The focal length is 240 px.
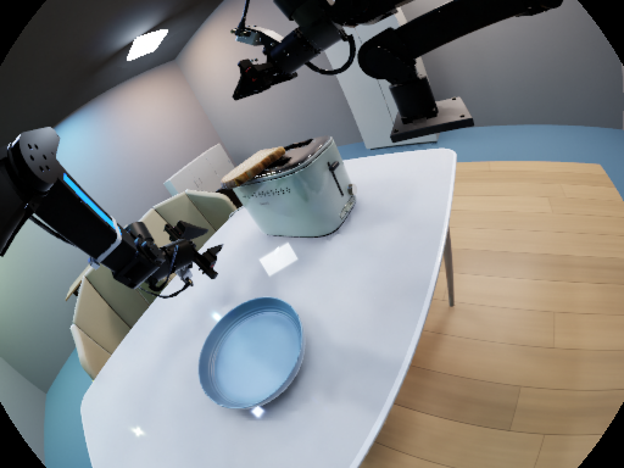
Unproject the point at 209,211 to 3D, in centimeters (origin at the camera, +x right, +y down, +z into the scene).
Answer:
(-47.3, -10.4, 105.1)

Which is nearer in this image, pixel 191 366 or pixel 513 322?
pixel 191 366

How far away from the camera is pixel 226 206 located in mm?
1041

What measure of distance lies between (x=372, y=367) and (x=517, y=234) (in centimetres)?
136.9

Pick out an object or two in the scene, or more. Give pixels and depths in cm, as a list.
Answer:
- pale green toaster [278,209]: 54.3 cm
- brown bread slice [235,180]: 48.9 cm
- light blue plate [258,351]: 37.0 cm

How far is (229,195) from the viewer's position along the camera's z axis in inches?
83.88

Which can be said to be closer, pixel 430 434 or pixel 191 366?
pixel 191 366

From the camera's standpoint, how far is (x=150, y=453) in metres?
0.248

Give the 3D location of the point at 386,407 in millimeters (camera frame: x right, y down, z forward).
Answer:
(89, 206, 229)

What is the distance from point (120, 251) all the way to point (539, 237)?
1.706m

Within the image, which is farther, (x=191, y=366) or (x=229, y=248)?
(x=229, y=248)

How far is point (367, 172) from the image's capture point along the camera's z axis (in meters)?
0.716

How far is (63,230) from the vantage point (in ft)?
0.576

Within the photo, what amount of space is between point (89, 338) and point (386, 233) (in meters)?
1.092

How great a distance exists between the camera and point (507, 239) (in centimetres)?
108.1

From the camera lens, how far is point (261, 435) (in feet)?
0.825

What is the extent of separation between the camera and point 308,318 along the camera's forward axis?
392 millimetres

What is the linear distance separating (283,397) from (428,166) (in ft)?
2.059
